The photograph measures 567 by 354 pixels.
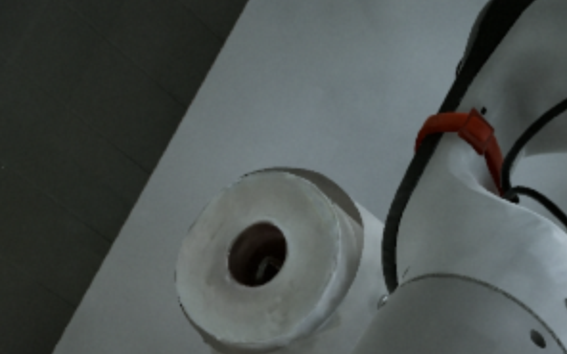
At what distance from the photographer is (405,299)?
1260mm

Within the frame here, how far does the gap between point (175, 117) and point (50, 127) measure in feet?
0.727

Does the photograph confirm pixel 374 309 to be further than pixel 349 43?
No

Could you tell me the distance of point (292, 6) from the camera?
2.106m

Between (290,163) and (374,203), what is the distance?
8.1 cm

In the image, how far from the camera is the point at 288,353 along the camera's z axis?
1701 millimetres

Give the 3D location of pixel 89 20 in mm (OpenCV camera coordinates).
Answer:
(-200, -162, 2760)

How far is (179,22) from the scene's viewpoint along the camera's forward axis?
289.5cm

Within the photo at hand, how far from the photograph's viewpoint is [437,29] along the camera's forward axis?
2.048 metres

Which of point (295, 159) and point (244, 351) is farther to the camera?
point (295, 159)

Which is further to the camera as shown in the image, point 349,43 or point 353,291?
point 349,43

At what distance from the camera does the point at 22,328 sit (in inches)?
112.86

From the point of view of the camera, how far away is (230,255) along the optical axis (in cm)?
172.3

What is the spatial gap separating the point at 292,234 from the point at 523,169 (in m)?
0.324

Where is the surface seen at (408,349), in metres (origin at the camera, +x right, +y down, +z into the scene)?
(0.058, 0.079, 1.227)

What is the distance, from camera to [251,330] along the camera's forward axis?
169.6 centimetres

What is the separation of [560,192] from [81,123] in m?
0.954

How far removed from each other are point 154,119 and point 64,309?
229 millimetres

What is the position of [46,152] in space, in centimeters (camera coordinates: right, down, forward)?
(-24.6, -2.6, 278.5)

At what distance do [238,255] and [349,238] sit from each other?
76mm

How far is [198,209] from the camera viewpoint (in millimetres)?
2076
